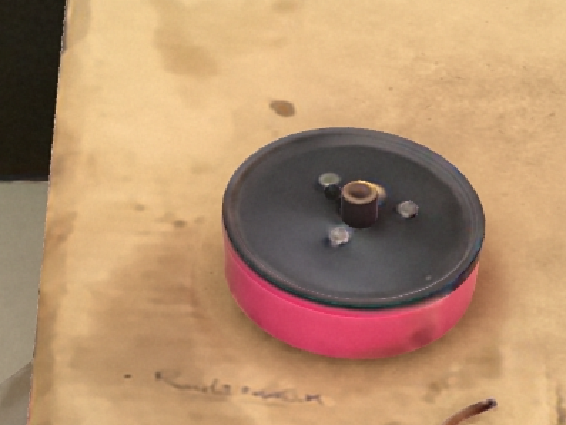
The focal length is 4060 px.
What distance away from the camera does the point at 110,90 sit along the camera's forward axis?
4.644 ft

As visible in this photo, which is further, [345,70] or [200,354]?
[345,70]

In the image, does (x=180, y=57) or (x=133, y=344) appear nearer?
(x=133, y=344)

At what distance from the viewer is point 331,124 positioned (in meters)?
1.406

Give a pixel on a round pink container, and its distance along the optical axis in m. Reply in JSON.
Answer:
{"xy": [441, 314], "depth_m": 1.318}

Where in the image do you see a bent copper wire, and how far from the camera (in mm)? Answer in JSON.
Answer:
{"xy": [469, 410], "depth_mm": 1300}

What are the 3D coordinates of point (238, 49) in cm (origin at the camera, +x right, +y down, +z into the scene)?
(-1.6, -5.8, 143.4)

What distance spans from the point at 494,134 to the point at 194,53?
11.2 centimetres

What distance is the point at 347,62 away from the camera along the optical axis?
143.1cm

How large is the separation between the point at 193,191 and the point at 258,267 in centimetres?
7.7

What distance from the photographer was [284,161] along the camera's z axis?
53.10 inches

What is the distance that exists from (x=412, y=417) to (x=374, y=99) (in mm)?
156

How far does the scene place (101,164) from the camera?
138.7 centimetres

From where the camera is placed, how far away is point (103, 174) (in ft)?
4.537

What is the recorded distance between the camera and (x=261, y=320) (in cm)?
132.1

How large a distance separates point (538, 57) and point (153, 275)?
0.582ft

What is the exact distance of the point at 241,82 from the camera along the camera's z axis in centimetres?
142.1

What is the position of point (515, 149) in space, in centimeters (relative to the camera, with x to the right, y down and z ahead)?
(8.0, -2.2, 139.9)
